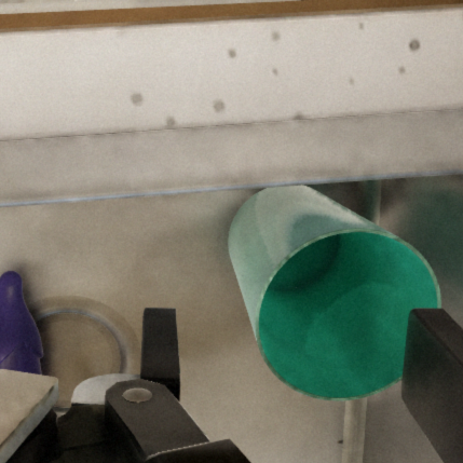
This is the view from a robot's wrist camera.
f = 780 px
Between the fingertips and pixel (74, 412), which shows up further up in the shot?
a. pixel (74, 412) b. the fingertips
b.
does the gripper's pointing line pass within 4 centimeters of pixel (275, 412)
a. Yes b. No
b.
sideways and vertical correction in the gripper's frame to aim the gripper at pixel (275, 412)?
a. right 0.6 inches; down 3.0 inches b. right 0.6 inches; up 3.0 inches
a.
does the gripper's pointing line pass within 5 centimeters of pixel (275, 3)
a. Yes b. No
b.
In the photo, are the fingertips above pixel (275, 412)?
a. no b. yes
b.
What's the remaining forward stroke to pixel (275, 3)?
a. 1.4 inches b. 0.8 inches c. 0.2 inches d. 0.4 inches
a.
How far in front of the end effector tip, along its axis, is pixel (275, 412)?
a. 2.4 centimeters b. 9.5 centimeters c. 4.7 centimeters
b.
